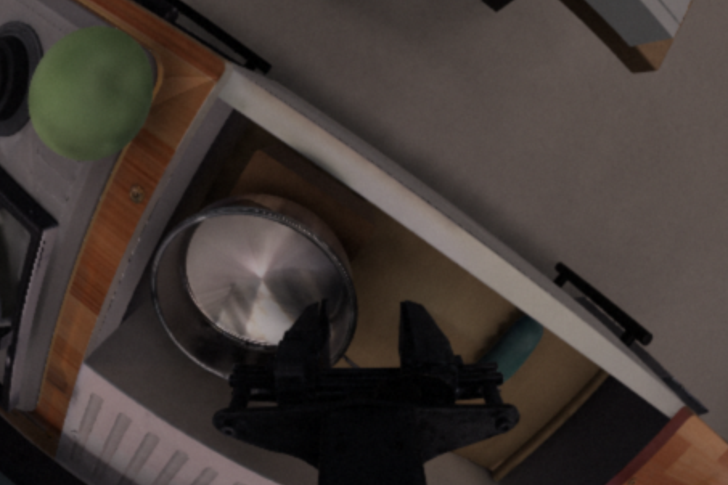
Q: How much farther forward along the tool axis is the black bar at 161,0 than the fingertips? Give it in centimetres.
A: 5.3
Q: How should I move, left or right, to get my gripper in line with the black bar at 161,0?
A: left
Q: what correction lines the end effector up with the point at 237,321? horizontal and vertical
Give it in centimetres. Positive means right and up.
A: (-7.0, -2.1)
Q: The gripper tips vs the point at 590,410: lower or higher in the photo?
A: higher
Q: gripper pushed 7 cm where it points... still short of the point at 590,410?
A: nope
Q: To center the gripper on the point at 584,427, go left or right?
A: right
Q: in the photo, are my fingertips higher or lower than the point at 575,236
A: lower
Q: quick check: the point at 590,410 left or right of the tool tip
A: right
